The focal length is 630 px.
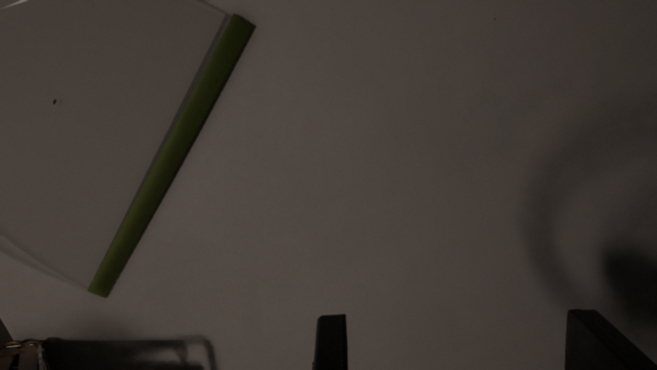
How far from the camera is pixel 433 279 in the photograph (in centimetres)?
40.9

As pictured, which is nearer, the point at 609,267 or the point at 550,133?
the point at 550,133

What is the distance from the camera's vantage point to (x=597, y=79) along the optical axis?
36.3 centimetres

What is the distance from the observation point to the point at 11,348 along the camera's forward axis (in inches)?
16.26

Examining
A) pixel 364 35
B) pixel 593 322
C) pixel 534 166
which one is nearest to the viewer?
pixel 593 322

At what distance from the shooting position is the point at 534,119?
0.37 m

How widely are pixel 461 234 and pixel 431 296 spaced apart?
1.86 inches

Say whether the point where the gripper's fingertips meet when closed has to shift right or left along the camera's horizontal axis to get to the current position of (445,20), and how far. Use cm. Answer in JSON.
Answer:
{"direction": "right", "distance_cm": 3.3}

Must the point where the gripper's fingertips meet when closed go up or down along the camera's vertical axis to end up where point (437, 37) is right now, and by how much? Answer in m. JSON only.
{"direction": "up", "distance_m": 0.124}

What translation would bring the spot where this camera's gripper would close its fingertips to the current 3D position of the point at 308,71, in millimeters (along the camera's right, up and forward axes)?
(-44, 106, 199)

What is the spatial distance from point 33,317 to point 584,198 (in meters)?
0.36

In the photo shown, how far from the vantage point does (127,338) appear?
42.7 centimetres

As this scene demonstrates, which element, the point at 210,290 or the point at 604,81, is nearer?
the point at 604,81

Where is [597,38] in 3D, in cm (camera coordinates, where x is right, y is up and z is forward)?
(15.1, 8.2, 35.5)

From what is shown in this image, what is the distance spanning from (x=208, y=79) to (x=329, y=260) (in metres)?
0.14

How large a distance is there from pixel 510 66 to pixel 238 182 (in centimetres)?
17.5

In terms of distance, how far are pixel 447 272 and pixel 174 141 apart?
0.622ft

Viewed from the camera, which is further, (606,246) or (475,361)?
(475,361)

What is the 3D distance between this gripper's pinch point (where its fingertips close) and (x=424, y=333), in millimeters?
266

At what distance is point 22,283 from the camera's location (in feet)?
1.36

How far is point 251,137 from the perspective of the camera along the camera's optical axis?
0.38 m

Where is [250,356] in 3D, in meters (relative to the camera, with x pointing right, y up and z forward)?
(-0.053, -0.117, 0.432)

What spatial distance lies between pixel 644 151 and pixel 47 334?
401 mm

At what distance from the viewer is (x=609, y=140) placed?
0.38 meters

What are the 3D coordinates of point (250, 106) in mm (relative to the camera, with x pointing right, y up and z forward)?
(-46, 46, 373)

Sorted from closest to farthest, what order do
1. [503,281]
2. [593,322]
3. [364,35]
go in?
[593,322] → [364,35] → [503,281]

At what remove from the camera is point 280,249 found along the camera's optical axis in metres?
0.40
